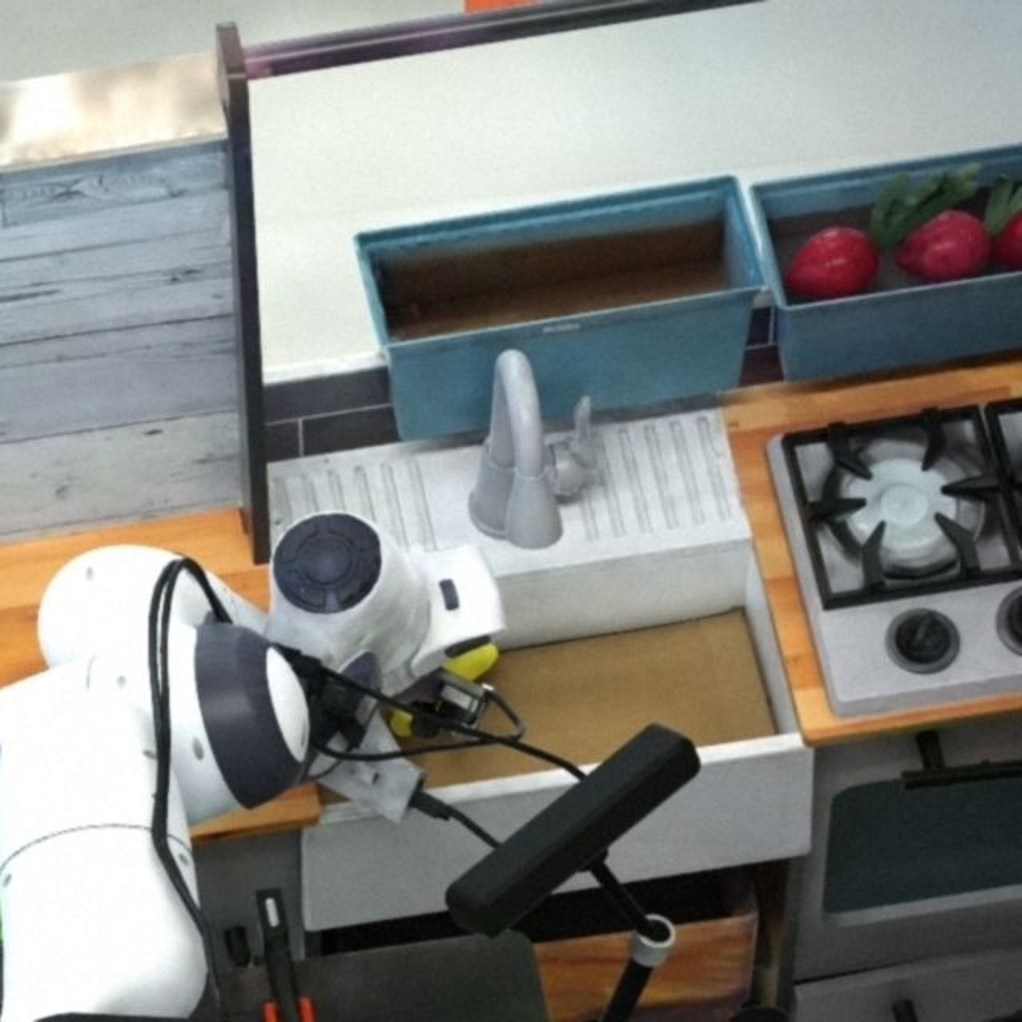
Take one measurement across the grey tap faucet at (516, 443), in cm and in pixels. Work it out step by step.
Real span: about 12.8 cm
Opposite edges: (499, 356), (537, 549)
Span in the image = sqrt((537 - 499)^2 + (549 - 356)^2) = 197 px
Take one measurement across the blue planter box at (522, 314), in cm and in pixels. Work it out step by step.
Real span: about 26.1 cm
Opposite edges: (376, 337), (766, 276)
Span in the image = sqrt((766 - 376)^2 + (337 - 276)^2) = 395 px
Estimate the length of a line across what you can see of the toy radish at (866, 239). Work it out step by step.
Real span: about 12.5 cm
Opposite edges: (804, 295), (941, 173)
Span in the image = sqrt((941 - 804)^2 + (295 - 173)^2) = 183 px
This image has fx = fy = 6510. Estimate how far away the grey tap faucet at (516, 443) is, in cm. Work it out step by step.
Depth = focal length * real span / span in the image = 6510 * 12.8 / 197 = 423.0 cm
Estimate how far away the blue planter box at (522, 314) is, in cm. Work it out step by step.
Depth = focal length * real span / span in the image = 6510 * 26.1 / 395 = 430.2 cm
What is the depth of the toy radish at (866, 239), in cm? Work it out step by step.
Depth = focal length * real span / span in the image = 6510 * 12.5 / 183 = 444.7 cm
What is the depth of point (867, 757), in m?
4.379
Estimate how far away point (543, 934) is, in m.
4.637
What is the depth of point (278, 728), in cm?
370.2
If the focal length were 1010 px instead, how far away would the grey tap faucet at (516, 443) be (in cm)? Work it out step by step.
Depth = focal length * real span / span in the image = 1010 * 12.8 / 197 = 65.6 cm
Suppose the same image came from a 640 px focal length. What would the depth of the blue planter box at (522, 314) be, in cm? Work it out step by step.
Depth = focal length * real span / span in the image = 640 * 26.1 / 395 = 42.3 cm
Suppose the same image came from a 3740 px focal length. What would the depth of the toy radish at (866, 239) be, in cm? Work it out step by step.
Depth = focal length * real span / span in the image = 3740 * 12.5 / 183 = 255.5 cm
